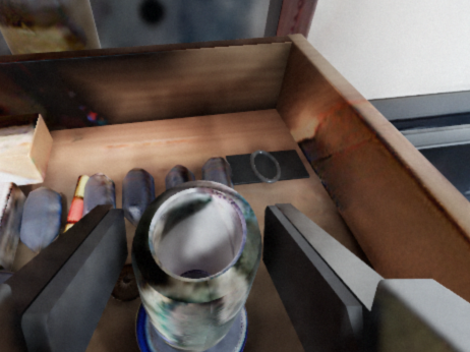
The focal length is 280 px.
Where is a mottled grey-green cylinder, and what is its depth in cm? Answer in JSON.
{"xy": [186, 308], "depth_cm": 5.9}
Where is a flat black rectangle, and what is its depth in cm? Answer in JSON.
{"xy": [253, 169], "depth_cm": 18.0}
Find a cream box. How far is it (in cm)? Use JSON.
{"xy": [6, 157], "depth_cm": 15.9}
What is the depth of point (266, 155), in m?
0.19
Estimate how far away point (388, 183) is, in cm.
12.7
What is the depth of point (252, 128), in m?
0.21
